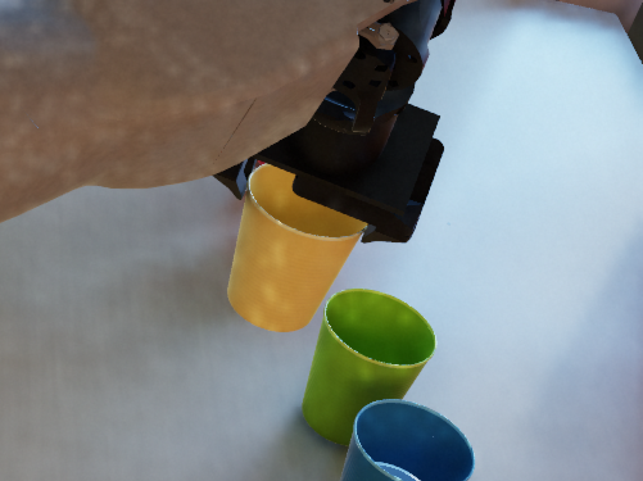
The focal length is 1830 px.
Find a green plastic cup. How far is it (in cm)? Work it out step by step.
Position in the image: (357, 335)
Opposite edges: (310, 426), (400, 299)
Size in the image = √((400 - 310)² + (426 - 299)²) = 156 px
True size ≈ 10.1 cm
Depth = focal length · true size / size in the image = 1830 · 10.1 / 156 = 118.5 cm
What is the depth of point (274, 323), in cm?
109.1
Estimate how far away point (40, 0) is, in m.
0.800
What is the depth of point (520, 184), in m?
1.527
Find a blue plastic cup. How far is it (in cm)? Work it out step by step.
Position in the image: (393, 447)
Opposite edges: (346, 455), (474, 455)
Size in the image = 474 - 346 = 128 px
True size ≈ 7.7 cm
Depth = focal length · true size / size in the image = 1830 · 7.7 / 128 = 110.1 cm
